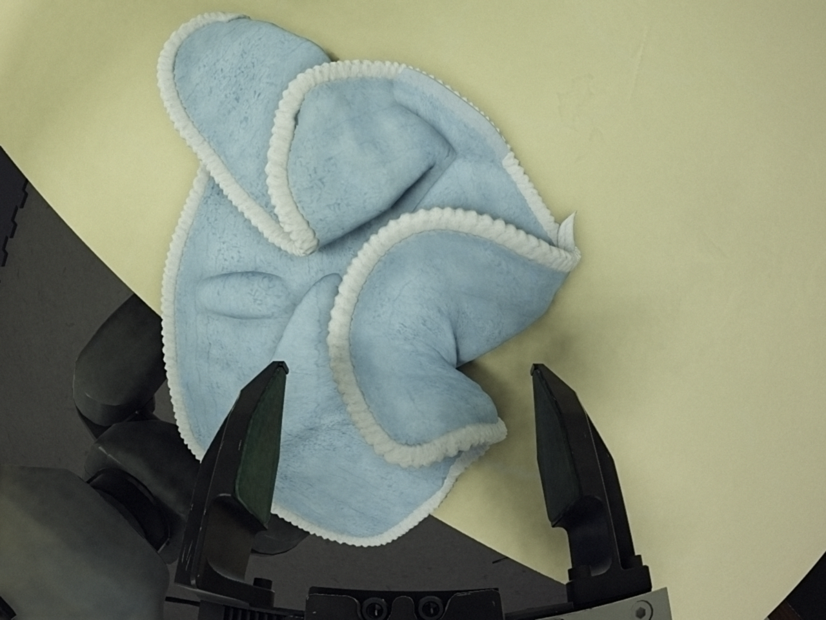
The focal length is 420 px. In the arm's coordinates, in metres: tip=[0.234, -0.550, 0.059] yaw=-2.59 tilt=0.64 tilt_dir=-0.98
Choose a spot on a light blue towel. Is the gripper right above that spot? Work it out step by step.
Light blue towel: at (301, 175)
Going straight down, the gripper lands at: (413, 330)
Gap right in the image ~ -0.045 m
Gap up in the image ~ 0.068 m
Image right, in the arm's axes = (cos(yaw), sin(yaw)) = (cos(-2.59), sin(-2.59)) = (-0.852, -0.524)
Image up, in the arm's axes = (-sin(yaw), cos(yaw)) = (0.524, -0.852)
Move = gap right * image right + gap up * image up = -0.045 * (-0.852, -0.524) + 0.068 * (0.524, -0.852) = (0.074, -0.034) m
New position = tip + move = (0.234, -0.550) + (0.074, -0.034) = (0.308, -0.584) m
Distance to move = sqrt(0.074**2 + (-0.034)**2) = 0.081 m
Lined up (within 0.02 m)? 0.081 >= 0.02, so no
